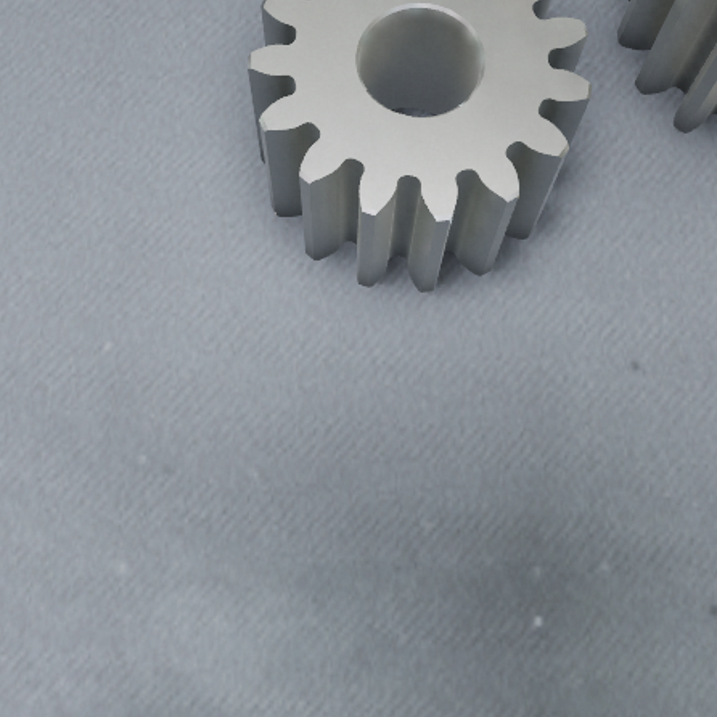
Calculate the distance from the surface at x=44, y=624 to the surface at x=397, y=335. 6.1 cm
Compute the depth of the surface at x=642, y=692 in camera coordinates. 13.6 cm
Can you tell how far the surface at x=566, y=627 is from the camera? 13.8 cm
